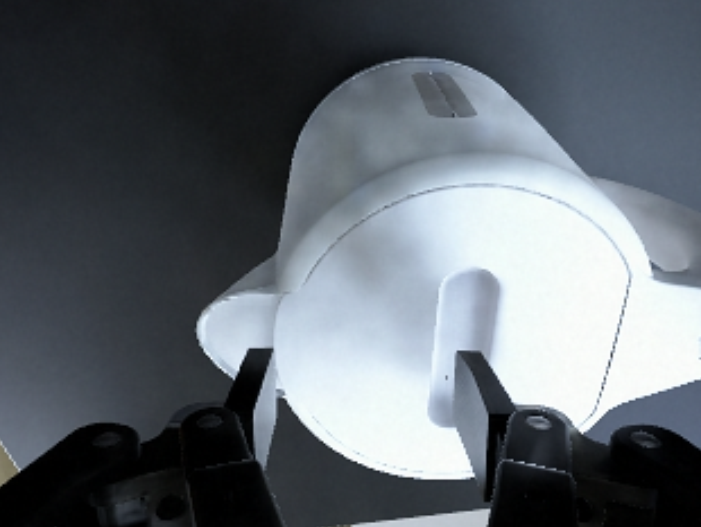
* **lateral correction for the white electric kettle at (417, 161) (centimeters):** 1.4 right
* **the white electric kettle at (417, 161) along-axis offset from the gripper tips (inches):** 0.3
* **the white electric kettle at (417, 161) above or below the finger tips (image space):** above
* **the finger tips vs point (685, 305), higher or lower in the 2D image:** lower
